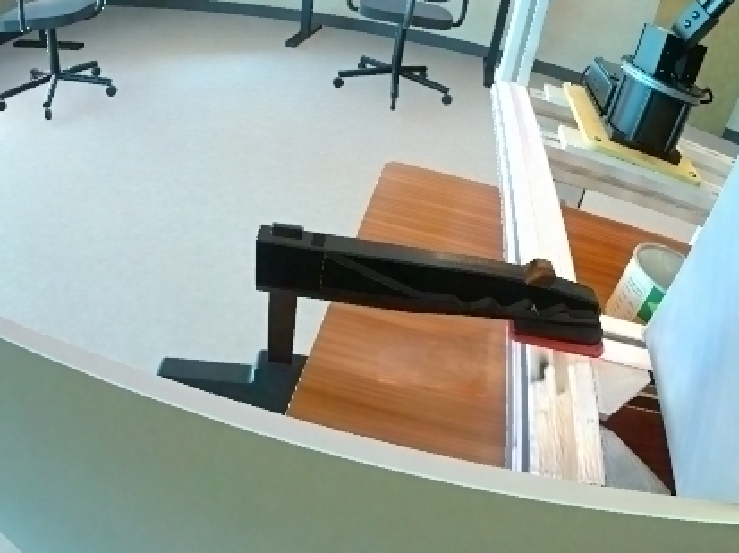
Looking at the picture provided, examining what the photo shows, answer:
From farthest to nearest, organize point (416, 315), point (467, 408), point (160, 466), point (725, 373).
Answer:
point (416, 315), point (467, 408), point (725, 373), point (160, 466)

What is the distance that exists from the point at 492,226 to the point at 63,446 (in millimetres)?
381

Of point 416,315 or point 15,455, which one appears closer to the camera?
point 15,455

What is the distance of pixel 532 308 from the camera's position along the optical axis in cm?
27.5

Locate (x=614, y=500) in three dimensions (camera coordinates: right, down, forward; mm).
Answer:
(41, 37, 74)

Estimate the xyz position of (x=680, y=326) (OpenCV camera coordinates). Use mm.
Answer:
(168, 27, 246)

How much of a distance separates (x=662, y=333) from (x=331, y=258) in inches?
7.53

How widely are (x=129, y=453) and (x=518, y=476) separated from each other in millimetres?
76

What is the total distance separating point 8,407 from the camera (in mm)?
102

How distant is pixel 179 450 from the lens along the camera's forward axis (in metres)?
0.088

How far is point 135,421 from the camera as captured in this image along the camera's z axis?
0.282 feet

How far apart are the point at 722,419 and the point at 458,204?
11.83 inches

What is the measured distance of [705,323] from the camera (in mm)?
221

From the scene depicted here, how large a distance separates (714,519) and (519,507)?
0.125 ft

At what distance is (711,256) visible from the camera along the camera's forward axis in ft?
0.747

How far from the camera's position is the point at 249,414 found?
0.259 feet

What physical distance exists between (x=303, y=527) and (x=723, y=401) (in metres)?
0.195

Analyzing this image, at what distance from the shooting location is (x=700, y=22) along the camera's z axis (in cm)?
39.8

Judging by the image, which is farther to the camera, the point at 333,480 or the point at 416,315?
the point at 416,315

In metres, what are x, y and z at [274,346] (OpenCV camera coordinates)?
(-0.057, 0.042, 0.309)

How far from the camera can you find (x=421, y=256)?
10.32 inches

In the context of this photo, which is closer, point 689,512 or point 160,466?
point 689,512

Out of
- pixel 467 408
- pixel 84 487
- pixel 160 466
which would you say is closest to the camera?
pixel 160 466
